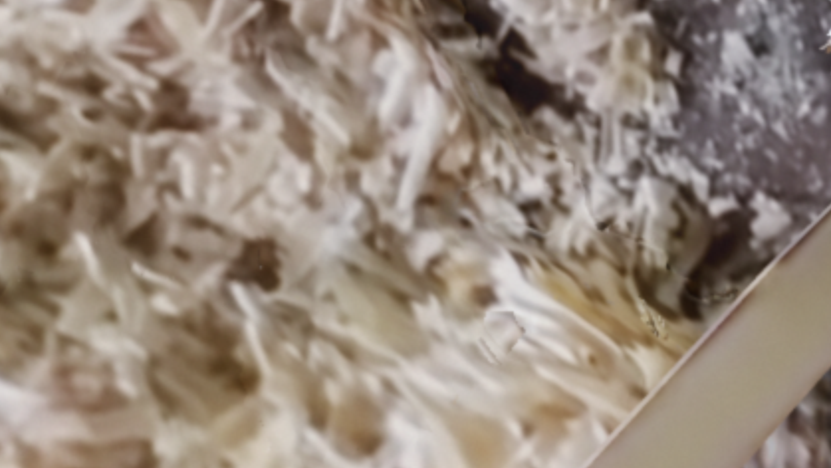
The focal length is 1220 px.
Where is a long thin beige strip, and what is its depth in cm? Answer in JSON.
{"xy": [675, 425], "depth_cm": 16.7}
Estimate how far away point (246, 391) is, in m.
0.276
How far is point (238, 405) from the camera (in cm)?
27.3
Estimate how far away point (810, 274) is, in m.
0.185
